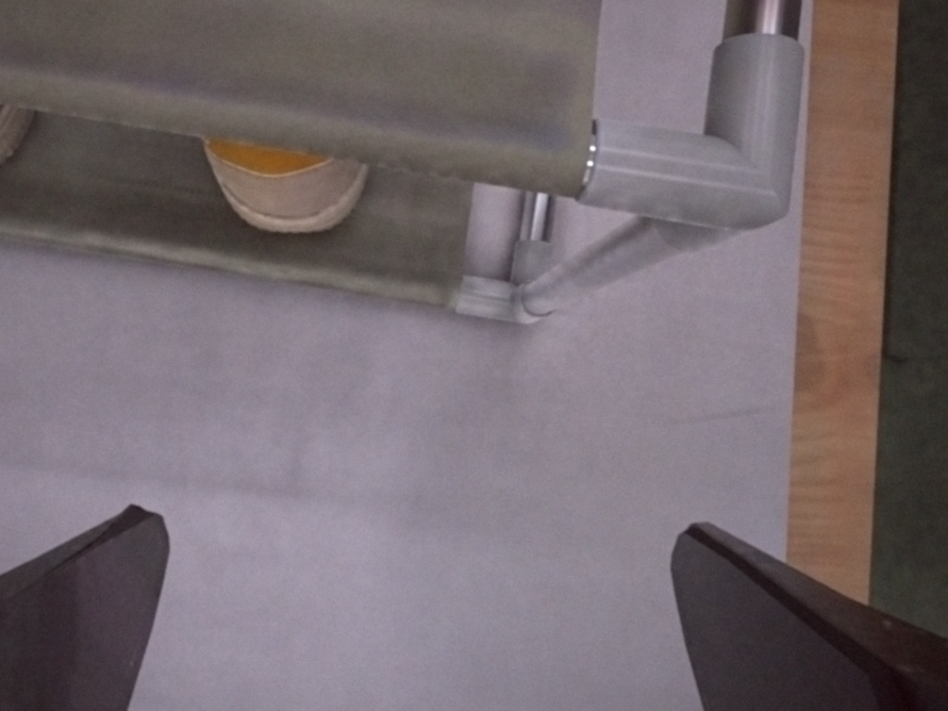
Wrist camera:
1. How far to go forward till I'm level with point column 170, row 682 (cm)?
5.5 cm
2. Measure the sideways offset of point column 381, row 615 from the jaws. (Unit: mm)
left by 12 mm
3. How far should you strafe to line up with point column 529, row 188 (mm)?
right by 18 mm
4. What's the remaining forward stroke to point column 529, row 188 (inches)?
1.3 in
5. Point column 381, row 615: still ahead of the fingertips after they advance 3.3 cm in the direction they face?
yes
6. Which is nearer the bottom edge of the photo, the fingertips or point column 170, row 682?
point column 170, row 682
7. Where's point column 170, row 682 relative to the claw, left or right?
left
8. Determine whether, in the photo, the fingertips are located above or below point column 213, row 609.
above
